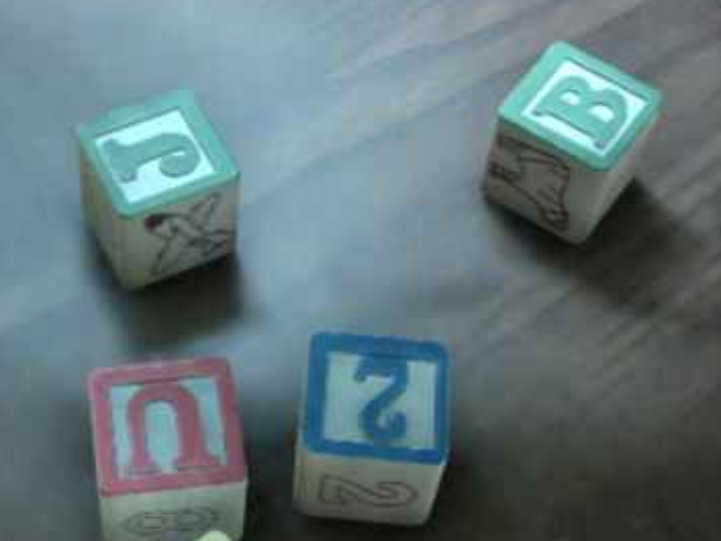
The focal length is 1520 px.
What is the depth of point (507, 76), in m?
0.407
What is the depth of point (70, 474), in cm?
33.9
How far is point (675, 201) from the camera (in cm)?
38.5
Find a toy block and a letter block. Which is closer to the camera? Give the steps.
Toy block: at (376, 380), depth ≈ 32.0 cm
Letter block: at (579, 162), depth ≈ 35.4 cm
Compare the depths: 32.0 < 35.4
Closer to the camera: toy block
